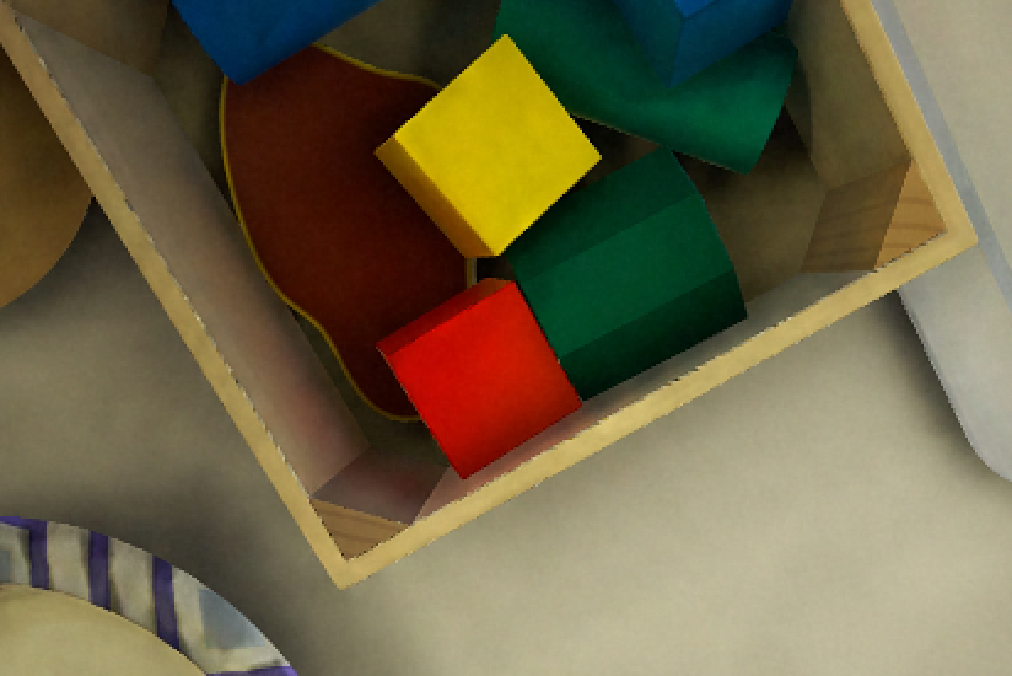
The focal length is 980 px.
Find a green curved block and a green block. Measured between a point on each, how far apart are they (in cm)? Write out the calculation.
Green curved block: at (563, 6), depth: about 19.0 cm
Green block: at (659, 269), depth: about 19.0 cm
Difference across the image: about 5.4 cm
Depth difference = 19.0 - 19.0 = 0.0 cm
Straight-line distance = sqrt(difference across the image^2 + depth difference^2) = sqrt(5.4^2 + 0.0^2) = 5.4 cm
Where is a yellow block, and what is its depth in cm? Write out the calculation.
Position in the image: (504, 119)
Edge pixels: (438, 93), (544, 211)
Apparent size = sqrt((544 - 438)^2 + (211 - 93)^2) = 159 px
Actual size: about 2.9 cm
Depth = focal length * actual size / apparent size = 980 * 2.9 / 159 = 17.9 cm
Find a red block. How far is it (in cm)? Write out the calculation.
Position in the image: (512, 394)
Edge pixels: (417, 412), (545, 336)
Apparent size = sqrt((545 - 417)^2 + (412 - 336)^2) = 149 px
Actual size: about 2.9 cm
Depth = focal length * actual size / apparent size = 980 * 2.9 / 149 = 19.1 cm
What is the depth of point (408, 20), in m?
0.217
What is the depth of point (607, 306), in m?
0.191
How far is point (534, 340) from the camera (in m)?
0.194
